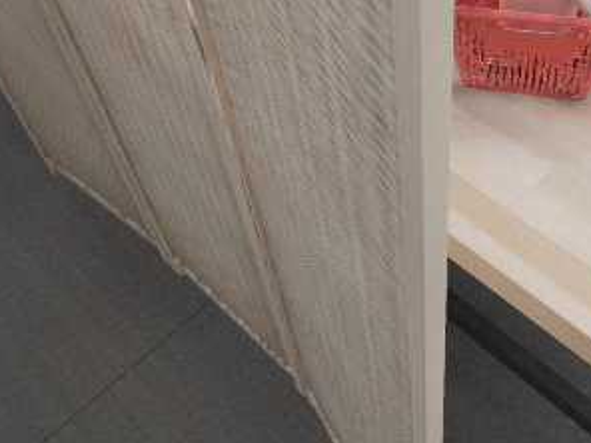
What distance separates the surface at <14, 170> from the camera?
1.92 metres
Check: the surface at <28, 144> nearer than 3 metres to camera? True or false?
true
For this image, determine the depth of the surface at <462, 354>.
1.56 metres
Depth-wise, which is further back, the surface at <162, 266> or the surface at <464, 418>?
the surface at <162, 266>
